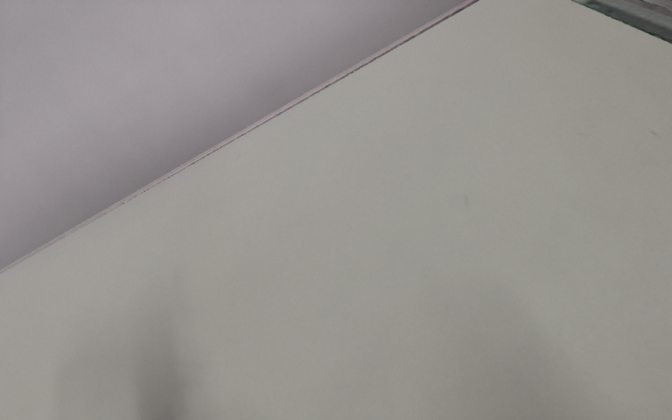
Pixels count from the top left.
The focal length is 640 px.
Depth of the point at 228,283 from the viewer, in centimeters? Roughly 35.4 cm
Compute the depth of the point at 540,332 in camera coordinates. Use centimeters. Roughly 24.5 cm
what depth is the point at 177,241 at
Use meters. Roughly 0.412 m
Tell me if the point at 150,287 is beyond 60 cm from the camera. No
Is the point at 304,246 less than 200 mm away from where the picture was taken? No
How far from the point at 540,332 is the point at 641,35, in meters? Roughly 0.203 m
